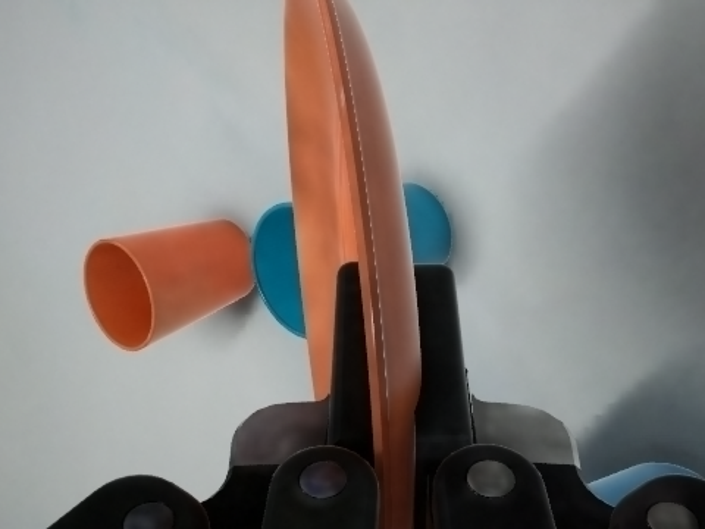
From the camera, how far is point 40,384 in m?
0.542

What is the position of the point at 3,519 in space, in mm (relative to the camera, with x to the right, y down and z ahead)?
(-200, 146, 614)

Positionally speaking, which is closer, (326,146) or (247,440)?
(247,440)

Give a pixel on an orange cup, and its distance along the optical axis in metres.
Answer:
[165,269], 0.366 metres

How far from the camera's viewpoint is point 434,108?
325 millimetres

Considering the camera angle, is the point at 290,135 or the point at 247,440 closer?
the point at 247,440

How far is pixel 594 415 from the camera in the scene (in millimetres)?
315

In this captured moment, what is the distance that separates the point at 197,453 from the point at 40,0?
0.204 m

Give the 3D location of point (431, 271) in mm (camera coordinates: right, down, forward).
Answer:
(11, 1, 147)

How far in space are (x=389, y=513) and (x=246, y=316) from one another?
0.973ft

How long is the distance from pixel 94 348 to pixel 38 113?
0.110 metres

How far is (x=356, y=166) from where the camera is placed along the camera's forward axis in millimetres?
115

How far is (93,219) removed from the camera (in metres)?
0.470

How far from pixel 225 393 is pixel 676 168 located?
0.224m

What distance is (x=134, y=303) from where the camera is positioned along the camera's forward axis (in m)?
0.398

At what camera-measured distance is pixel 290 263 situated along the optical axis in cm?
32.8

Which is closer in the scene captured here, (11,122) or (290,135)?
(290,135)

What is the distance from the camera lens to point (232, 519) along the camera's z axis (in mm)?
116
